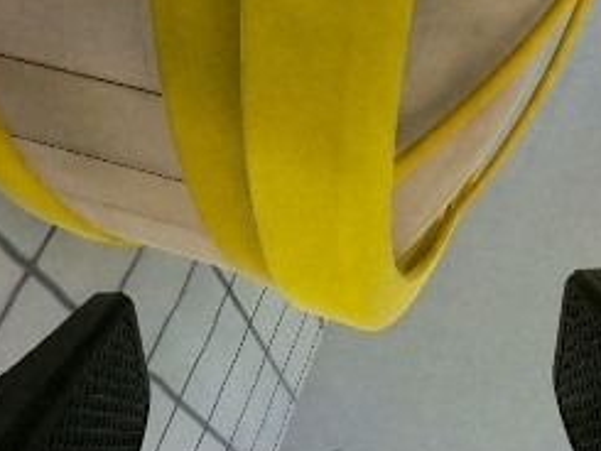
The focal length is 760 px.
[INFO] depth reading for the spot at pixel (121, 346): 0.110m
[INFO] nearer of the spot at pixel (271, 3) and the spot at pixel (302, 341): the spot at pixel (271, 3)
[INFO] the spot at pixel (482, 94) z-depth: 0.132m
